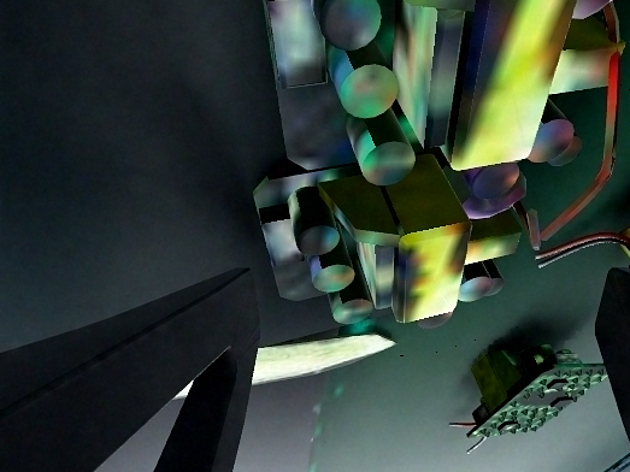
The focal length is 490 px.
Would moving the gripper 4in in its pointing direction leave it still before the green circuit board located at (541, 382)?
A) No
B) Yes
A)
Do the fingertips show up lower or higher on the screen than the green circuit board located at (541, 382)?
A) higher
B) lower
A)
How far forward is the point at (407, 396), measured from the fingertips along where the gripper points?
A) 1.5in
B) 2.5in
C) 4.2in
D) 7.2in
B)
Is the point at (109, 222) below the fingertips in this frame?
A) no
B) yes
A)
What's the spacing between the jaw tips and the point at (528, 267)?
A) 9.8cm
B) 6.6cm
B)
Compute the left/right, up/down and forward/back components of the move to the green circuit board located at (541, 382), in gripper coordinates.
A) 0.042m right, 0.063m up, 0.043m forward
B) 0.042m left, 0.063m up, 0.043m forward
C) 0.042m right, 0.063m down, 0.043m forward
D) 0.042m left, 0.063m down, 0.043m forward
C)
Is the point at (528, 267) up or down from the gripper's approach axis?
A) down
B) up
A)
